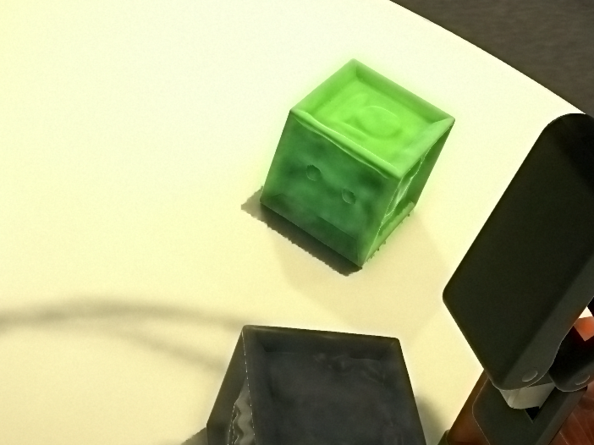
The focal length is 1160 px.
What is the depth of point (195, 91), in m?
0.546
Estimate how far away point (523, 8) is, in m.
2.252
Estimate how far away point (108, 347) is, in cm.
41.8
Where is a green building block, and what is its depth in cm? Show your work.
Position in the image: (348, 152)
Edges: (308, 233), (396, 83)
Size in pixels = √((396 − 308)² + (233 − 83)²) = 174 px
True size ≈ 7.5 cm
Depth = focal length × true size / size in pixels = 1160 × 7.5 / 174 = 50.0 cm
